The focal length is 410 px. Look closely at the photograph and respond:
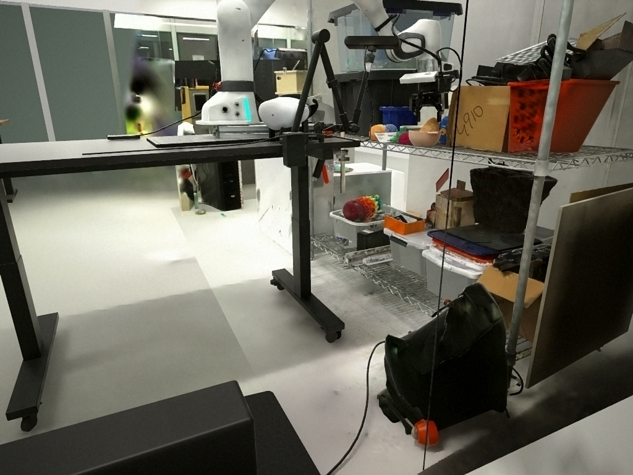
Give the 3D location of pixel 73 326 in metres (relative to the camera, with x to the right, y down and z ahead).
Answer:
(-1.032, 0.376, 1.757)

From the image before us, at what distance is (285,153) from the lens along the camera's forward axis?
1.265 m

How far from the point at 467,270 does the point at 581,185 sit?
1081mm

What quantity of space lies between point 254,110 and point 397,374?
0.989 metres

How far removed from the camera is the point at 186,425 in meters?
0.771

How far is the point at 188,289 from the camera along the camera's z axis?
209.0 centimetres

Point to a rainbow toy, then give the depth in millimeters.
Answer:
(361, 213), 2178 millimeters

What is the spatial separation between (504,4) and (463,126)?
1325 millimetres

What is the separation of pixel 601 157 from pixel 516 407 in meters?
1.387

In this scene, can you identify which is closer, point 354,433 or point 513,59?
point 354,433

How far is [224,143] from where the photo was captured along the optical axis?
1337 millimetres

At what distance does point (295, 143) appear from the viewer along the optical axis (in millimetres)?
1249

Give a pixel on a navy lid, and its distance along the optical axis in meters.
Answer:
[470, 249], 1.557 meters

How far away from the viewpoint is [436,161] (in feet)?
9.516

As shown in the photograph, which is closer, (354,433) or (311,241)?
(354,433)

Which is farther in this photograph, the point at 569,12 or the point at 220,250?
the point at 220,250

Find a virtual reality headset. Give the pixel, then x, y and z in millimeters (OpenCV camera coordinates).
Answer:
(282, 108), at (-103, -394, 1266)

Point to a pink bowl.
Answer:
[433, 136]

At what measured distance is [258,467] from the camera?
1063 millimetres

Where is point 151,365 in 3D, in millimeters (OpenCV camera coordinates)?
(-595, 462, 1489)

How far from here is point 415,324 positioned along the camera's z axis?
1751 millimetres
